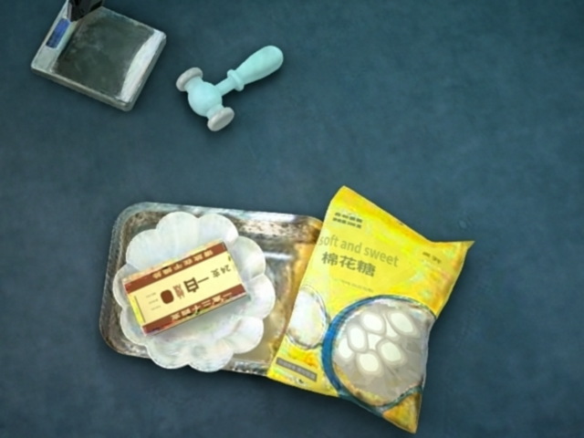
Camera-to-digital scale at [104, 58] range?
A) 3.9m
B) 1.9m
B)
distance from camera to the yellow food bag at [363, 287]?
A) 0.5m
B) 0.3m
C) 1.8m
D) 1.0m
C)
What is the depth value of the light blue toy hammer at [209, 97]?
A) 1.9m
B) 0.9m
A)
